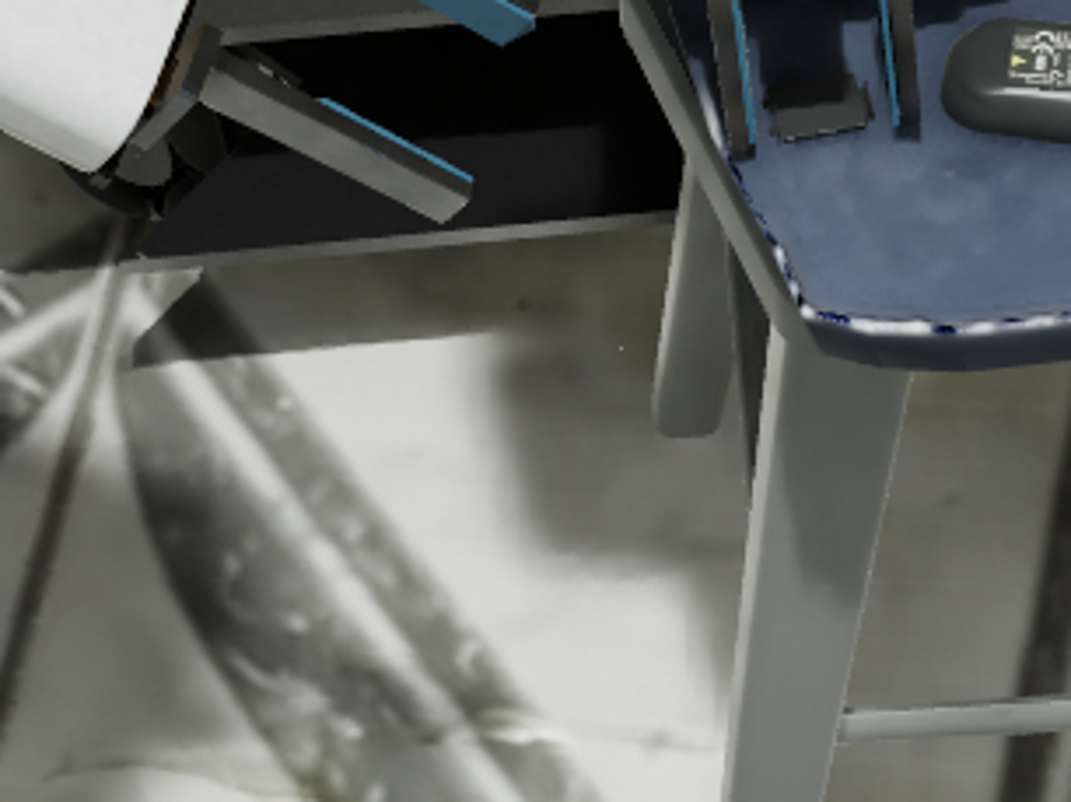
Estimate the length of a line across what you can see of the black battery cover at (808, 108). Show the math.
Actual span: about 3.3 cm
Edges: (774, 115), (870, 98)
Span in the image = sqrt((870 - 774)^2 + (115 - 98)^2) = 97 px
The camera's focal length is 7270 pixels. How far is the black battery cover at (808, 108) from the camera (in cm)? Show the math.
Distance = focal length * actual span / span in the image = 7270 * 3.3 / 97 = 247.3 cm
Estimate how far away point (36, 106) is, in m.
2.11
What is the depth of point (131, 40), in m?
2.12
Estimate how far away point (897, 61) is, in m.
2.34
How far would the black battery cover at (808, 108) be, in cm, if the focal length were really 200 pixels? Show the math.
Distance = focal length * actual span / span in the image = 200 * 3.3 / 97 = 6.8 cm
